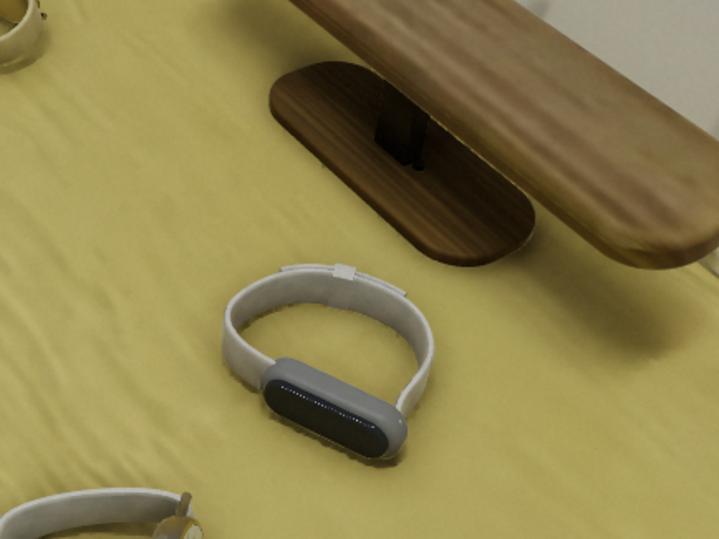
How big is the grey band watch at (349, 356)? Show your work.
True size ≈ 7.0 cm
Edges: (232, 298), (422, 393)
Size in the image = sqrt((422 - 232)^2 + (393 - 298)^2) = 212 px
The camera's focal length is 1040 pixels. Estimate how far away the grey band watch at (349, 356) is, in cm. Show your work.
Depth = focal length * true size / size in the image = 1040 * 7.0 / 212 = 34.3 cm
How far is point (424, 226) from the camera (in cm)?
39.2
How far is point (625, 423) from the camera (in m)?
0.347
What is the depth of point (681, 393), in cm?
35.7
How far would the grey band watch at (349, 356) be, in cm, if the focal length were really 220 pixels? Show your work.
Depth = focal length * true size / size in the image = 220 * 7.0 / 212 = 7.3 cm
